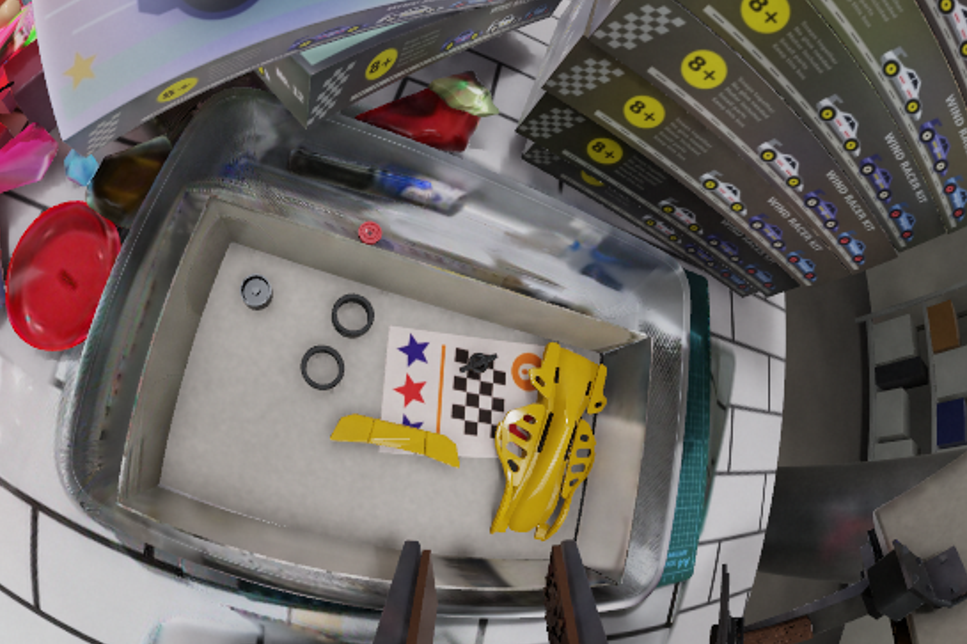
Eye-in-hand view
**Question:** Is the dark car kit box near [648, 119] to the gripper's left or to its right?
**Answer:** right

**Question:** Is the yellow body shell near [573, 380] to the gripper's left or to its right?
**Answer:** right

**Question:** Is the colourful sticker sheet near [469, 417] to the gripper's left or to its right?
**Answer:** left

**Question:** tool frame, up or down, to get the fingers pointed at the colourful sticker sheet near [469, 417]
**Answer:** down

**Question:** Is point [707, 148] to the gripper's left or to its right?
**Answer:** right

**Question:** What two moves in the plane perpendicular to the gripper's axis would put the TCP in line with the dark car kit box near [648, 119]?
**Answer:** right: 8.0 cm; up: 13.6 cm

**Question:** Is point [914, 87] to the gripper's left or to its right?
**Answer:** right

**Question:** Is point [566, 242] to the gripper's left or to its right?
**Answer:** right

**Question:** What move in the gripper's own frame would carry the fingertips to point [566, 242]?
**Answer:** right: 4.7 cm; up: 6.8 cm; forward: 17.8 cm

